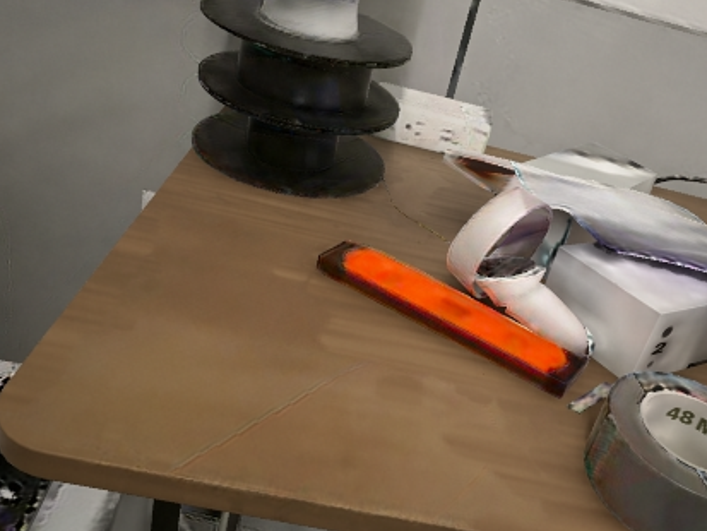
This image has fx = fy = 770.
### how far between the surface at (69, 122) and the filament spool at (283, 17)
Just about 462 mm.

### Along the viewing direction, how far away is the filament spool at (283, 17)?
Close to 694 mm.

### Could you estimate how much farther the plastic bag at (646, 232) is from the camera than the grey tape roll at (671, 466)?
Roughly 201 mm.

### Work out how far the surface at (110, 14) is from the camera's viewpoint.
Roughly 960 mm.

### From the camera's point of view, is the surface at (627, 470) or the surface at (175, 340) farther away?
The surface at (175, 340) sits farther back.

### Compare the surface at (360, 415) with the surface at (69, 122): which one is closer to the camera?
That's the surface at (360, 415).

